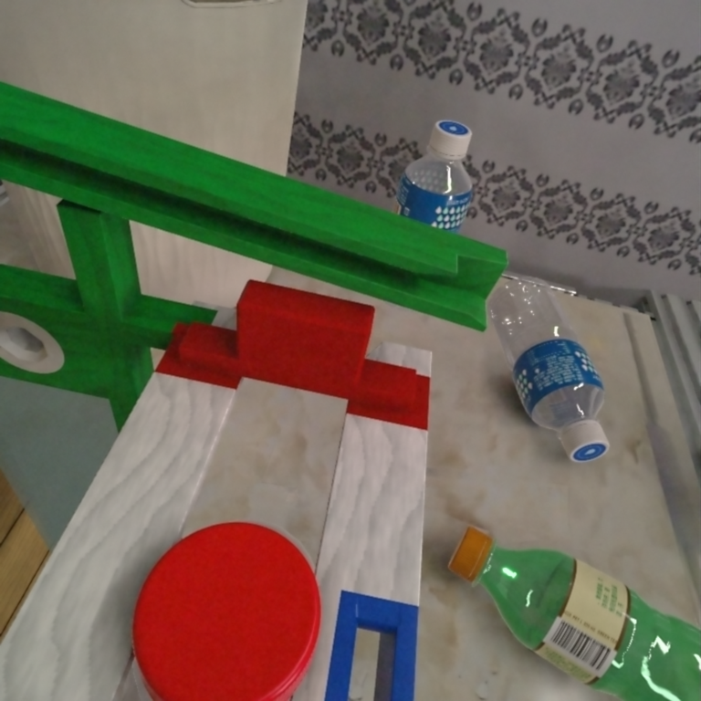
1. What depth does the camera see the spot at pixel (226,173) at in millimeters? Return JSON.
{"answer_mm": 109}
2. From this vantage point, how far off is the red block at (314,339) in millimeters? Return JSON.
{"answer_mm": 117}
3. How far off is the green plastic bottle at (643,654) from the spot at pixel (448,310) in millimeters? Return JSON.
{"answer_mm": 265}
4. Tell which is farther away: the spot at pixel (425,639) or the spot at pixel (393,513). Return JSON.
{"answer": "spot at pixel (425,639)"}
